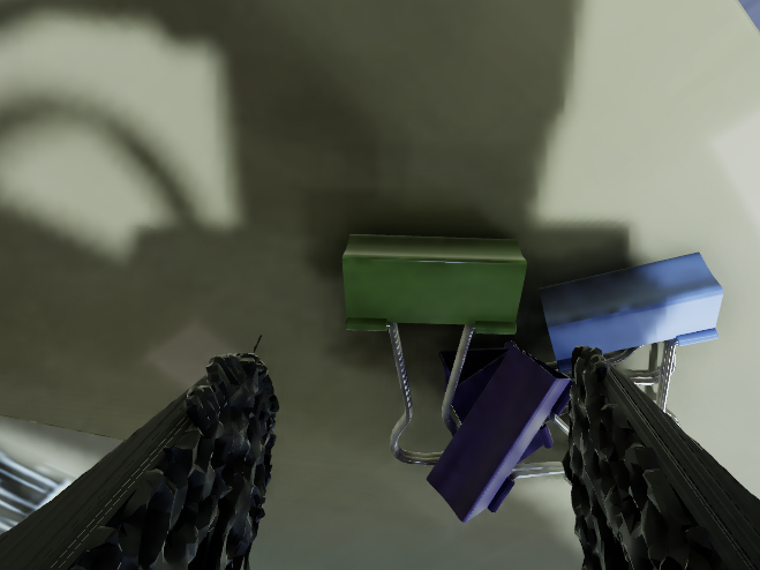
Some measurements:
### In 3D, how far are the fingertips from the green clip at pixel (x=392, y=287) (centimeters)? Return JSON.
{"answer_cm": 2.5}

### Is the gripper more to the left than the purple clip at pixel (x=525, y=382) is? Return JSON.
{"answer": true}

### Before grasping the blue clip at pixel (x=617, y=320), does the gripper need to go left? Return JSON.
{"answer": false}

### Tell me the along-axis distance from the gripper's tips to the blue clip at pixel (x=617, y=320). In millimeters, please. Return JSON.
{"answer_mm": 25}

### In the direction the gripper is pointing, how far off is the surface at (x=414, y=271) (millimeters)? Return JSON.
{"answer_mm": 24}

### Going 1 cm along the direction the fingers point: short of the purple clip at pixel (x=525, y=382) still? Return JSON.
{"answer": true}

